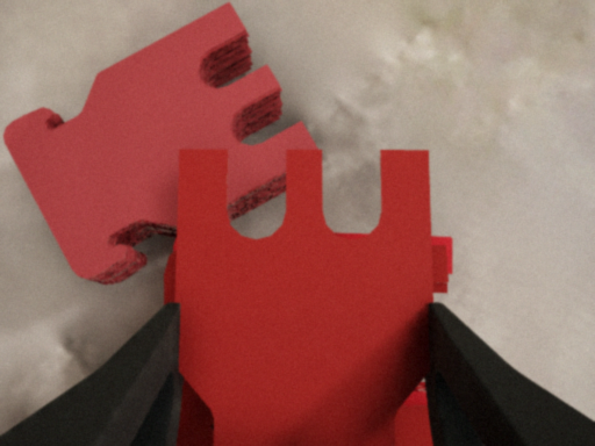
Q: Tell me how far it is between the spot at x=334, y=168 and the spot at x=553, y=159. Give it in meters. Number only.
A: 0.076
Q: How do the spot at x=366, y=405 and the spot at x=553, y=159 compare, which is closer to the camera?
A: spot at x=366, y=405
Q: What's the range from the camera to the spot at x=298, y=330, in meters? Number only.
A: 0.142
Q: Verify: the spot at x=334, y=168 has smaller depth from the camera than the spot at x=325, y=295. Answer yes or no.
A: no
